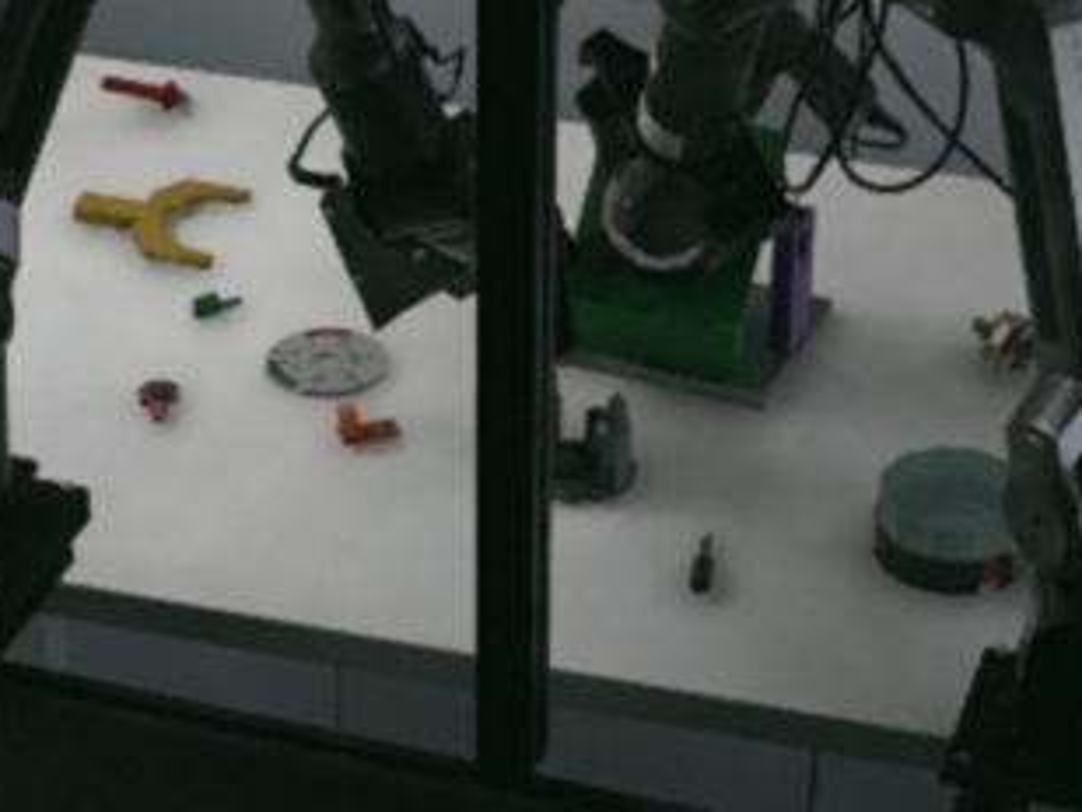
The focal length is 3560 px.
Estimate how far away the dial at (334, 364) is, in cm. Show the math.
Physical size ≈ 7.4 cm
Edges: (266, 364), (387, 364)
Apparent size = 387 − 266 = 121 px
Depth = focal length × physical size ÷ apparent size = 3560 × 7.4 ÷ 121 = 217.7 cm
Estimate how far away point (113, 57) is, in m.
2.652
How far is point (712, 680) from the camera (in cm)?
190.0
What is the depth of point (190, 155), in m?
2.417
